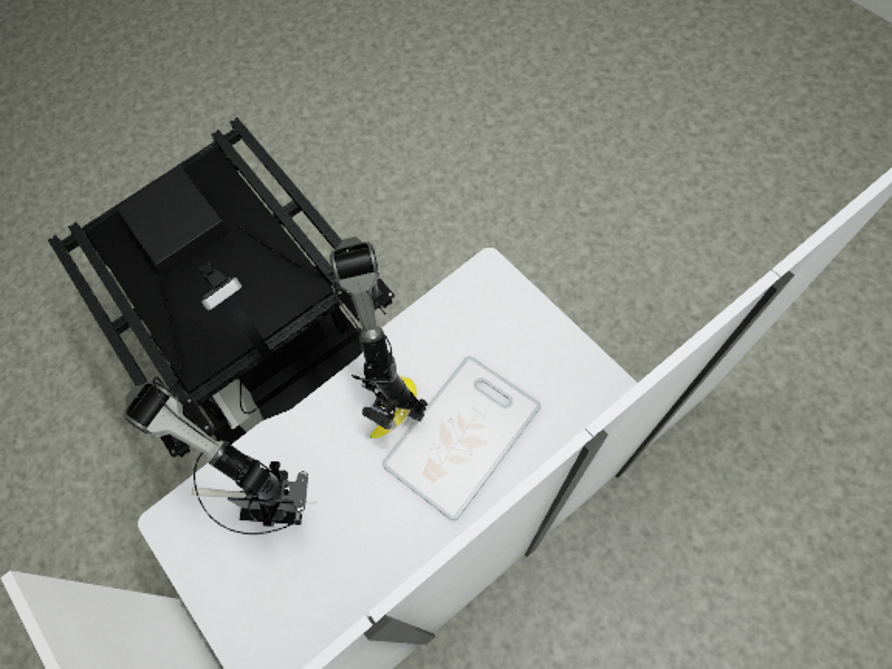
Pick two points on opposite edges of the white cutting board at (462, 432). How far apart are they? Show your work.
Physical size ≈ 36.7 cm
Edges: (417, 493), (504, 377)
Apparent size = √((504 − 417)² + (493 − 377)²) = 145 px
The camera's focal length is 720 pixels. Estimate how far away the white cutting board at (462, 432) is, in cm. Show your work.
Depth = focal length × physical size ÷ apparent size = 720 × 36.7 ÷ 145 = 182.2 cm
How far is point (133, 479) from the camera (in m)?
2.662
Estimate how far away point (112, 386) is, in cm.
282.9
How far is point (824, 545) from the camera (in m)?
2.257
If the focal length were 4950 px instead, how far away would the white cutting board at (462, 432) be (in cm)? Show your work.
Depth = focal length × physical size ÷ apparent size = 4950 × 36.7 ÷ 145 = 1252.9 cm
